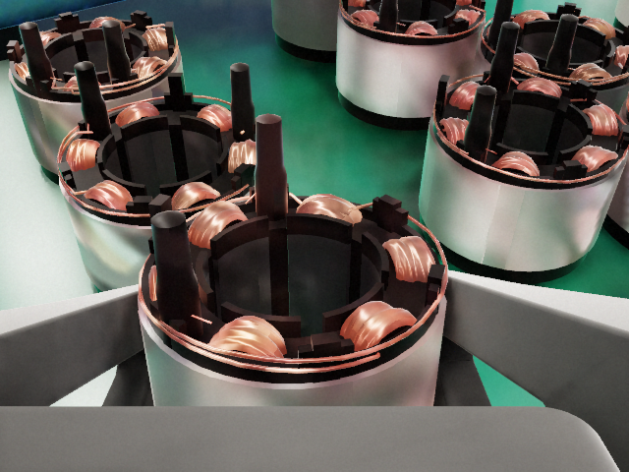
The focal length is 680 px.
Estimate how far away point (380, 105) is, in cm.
22.4
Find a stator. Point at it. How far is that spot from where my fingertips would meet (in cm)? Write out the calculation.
Where the fingertips would meet: at (295, 308), depth: about 12.7 cm
Stator: at (283, 311), depth: about 13.1 cm
Forward = object depth - fingertip depth = 13.1 - 12.7 = 0.4 cm
Right of the fingertips: about -0.2 cm
Down from the fingertips: about 0.1 cm
Distance = sqrt(forward^2 + right^2 + down^2) = sqrt(0.4^2 + (-0.2)^2 + 0.1^2) = 0.5 cm
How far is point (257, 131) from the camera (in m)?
0.116
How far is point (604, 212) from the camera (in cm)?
16.9
